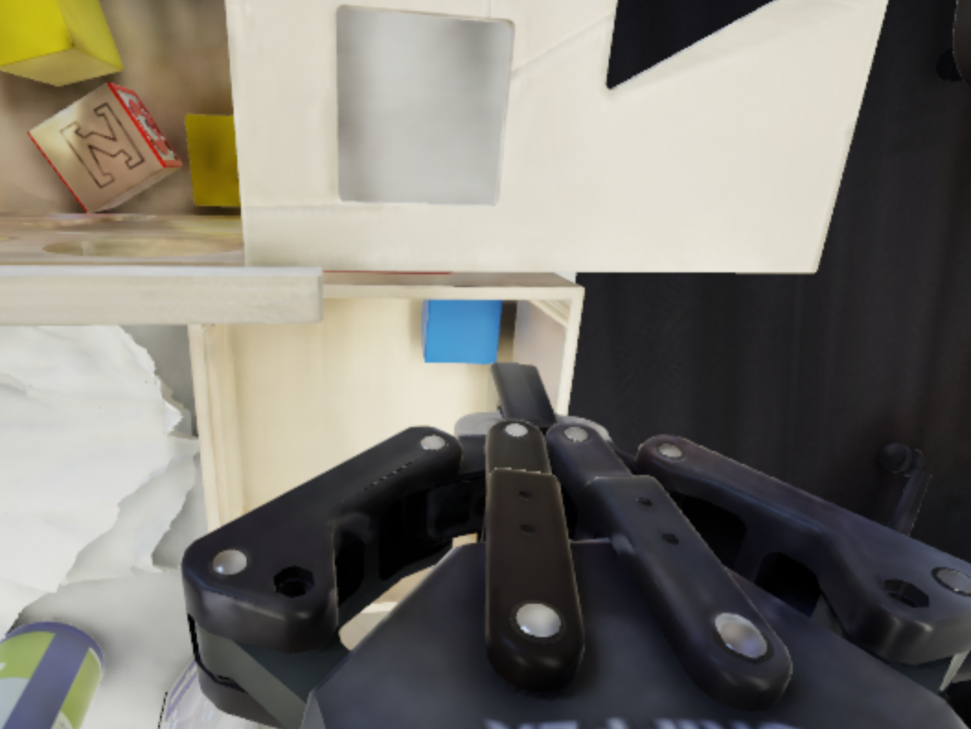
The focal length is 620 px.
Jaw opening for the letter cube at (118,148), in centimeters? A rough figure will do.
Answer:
4 centimeters
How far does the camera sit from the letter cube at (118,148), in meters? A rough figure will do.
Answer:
0.20 meters
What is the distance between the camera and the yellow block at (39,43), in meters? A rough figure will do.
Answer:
0.17 meters
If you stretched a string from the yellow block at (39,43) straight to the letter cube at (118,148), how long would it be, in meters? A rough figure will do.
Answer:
0.03 meters
